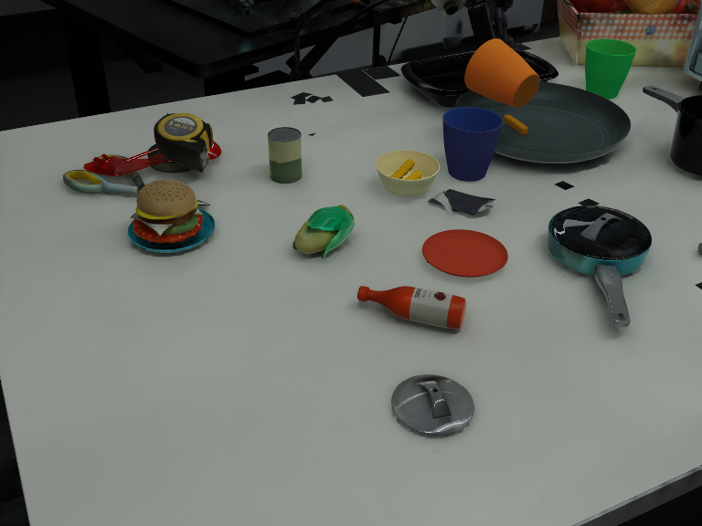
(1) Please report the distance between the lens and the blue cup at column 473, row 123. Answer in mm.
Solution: 1069 mm.
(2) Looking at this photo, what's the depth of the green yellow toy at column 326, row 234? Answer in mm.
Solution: 886 mm.
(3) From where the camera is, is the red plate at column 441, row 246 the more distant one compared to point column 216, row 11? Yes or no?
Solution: No.
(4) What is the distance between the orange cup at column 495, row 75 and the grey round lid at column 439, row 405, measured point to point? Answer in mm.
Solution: 540 mm.
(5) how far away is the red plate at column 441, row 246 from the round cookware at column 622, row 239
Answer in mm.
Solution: 200 mm.
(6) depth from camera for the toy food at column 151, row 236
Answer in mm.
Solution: 897 mm.
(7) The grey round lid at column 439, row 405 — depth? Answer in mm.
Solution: 687 mm.
